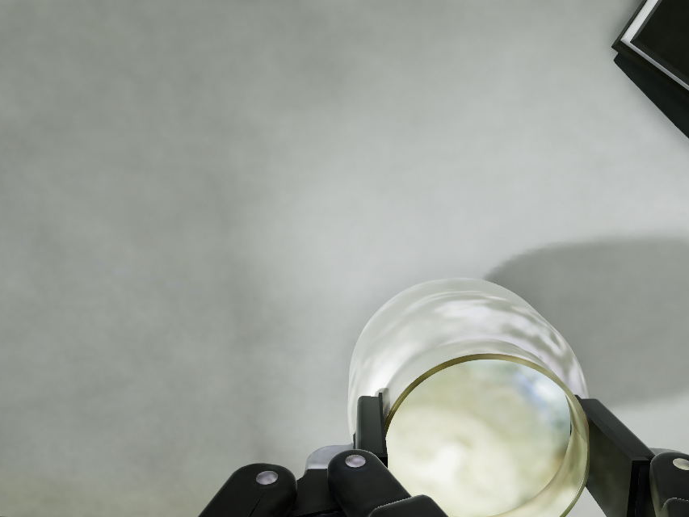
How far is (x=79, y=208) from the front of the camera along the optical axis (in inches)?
9.17

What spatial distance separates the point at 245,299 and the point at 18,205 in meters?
0.105

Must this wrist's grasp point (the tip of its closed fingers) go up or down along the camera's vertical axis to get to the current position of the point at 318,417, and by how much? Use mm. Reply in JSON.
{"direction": "down", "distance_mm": 24}

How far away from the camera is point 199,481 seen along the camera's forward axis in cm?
25.2

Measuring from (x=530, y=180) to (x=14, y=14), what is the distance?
22.4 cm

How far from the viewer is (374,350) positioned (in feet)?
0.542

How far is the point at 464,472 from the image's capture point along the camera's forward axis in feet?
0.534

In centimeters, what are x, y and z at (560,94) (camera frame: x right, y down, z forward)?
(9.1, -6.9, 21.8)

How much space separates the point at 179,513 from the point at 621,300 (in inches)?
8.97

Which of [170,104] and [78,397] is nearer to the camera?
[170,104]

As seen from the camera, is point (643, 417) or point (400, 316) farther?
point (643, 417)

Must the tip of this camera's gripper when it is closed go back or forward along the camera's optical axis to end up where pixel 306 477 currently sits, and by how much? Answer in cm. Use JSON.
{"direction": "back", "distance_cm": 4.4}

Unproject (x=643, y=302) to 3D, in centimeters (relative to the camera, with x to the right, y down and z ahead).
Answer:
(13.4, 2.0, 23.1)

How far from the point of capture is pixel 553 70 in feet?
0.712

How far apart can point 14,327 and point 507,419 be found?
21.4 cm

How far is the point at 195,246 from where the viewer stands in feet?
0.768

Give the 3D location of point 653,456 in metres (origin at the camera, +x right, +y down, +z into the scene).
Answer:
(0.073, 0.046, 0.121)

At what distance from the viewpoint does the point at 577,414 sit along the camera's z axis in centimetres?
14.5

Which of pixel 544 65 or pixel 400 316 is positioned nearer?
pixel 400 316

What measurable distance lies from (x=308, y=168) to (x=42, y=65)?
11.7 centimetres

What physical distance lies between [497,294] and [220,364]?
133 mm

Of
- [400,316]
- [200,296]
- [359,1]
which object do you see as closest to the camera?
[400,316]

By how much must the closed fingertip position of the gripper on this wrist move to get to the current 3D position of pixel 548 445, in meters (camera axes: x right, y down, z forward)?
(0.023, 0.008, -0.004)

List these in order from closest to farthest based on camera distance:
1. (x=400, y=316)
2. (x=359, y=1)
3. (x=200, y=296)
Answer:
(x=400, y=316) < (x=359, y=1) < (x=200, y=296)

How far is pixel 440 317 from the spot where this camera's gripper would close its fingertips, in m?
0.034

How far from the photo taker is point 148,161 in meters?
0.229

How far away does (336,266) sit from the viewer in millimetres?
233
